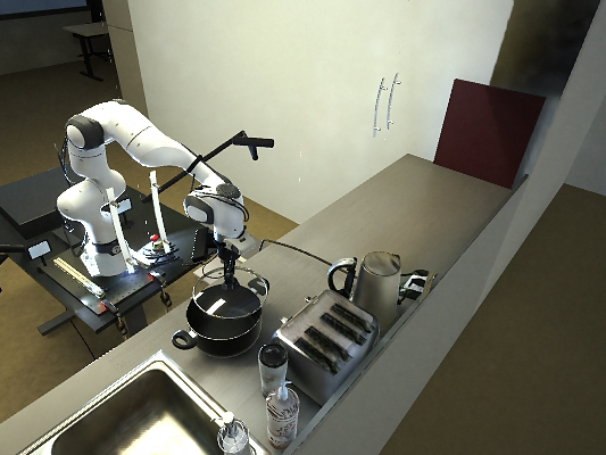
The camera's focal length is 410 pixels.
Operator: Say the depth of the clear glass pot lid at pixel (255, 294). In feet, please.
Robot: 4.4
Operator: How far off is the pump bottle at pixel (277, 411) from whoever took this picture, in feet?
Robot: 3.2
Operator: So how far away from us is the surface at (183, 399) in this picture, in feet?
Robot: 4.0
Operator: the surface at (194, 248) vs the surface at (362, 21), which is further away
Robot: surface at (362, 21)
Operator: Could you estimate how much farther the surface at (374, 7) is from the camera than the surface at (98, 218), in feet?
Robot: 3.0
